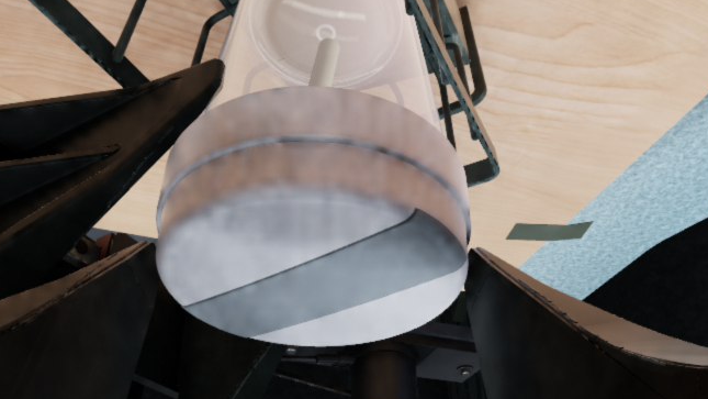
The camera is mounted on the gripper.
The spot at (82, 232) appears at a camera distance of 13cm.
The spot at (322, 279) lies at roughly 13cm from the camera.
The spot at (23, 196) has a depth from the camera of 15cm.
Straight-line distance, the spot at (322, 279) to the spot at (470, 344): 41cm.
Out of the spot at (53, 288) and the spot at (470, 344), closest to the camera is the spot at (53, 288).
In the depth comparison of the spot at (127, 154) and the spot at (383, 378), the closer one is the spot at (127, 154).
